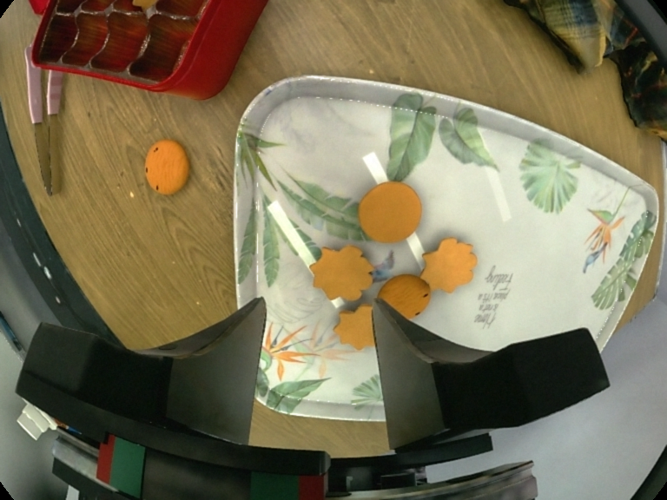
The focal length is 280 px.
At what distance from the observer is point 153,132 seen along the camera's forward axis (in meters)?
0.176

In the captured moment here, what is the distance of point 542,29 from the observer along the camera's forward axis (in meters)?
0.129

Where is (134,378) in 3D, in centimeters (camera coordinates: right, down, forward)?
(-4.0, 2.6, 4.2)

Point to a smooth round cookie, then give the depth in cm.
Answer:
[393, 207], 18.0 cm

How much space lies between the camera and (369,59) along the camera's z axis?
157 mm

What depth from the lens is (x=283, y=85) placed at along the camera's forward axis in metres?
0.148

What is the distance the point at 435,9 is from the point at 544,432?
0.499 m

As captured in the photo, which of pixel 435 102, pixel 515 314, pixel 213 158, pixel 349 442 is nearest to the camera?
pixel 435 102

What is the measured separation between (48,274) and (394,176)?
42.9 centimetres

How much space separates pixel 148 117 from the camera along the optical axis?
6.72 inches

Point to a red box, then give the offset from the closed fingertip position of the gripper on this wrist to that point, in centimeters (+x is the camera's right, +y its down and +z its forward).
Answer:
[237,19], offset (-5.1, -16.3, -1.9)

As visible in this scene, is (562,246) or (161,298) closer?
(562,246)

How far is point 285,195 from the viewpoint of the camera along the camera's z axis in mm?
189

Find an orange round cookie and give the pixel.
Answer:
[168, 163]

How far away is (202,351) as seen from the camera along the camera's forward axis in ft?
0.240

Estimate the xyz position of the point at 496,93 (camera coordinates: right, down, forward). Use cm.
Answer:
(12.0, -11.5, 15.9)

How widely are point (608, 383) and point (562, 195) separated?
0.734ft

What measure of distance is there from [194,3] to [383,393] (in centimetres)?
26.7

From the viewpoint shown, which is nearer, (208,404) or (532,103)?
(208,404)

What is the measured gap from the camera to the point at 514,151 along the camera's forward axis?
16.9cm
